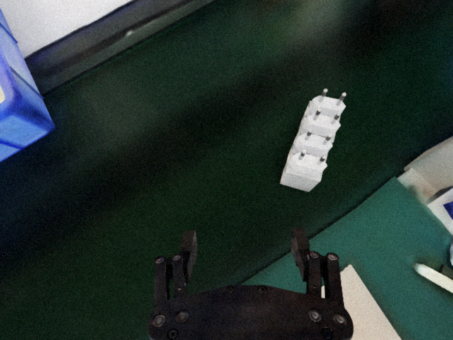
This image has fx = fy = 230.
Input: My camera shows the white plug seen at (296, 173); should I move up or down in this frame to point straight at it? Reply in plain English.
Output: For the fingers to point right at the white plug seen at (296, 173), the wrist-cam view says move up.
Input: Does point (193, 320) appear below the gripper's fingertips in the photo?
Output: Yes.
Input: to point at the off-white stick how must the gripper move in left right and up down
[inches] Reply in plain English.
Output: Getting the TCP in line with the off-white stick takes 7.6 inches right and 3.0 inches down.
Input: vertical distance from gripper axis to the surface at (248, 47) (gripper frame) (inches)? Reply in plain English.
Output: The vertical component of the surface at (248, 47)'s offset from the gripper axis, in the wrist image, is 5.8 inches up.
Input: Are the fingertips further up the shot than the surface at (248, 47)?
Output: No.
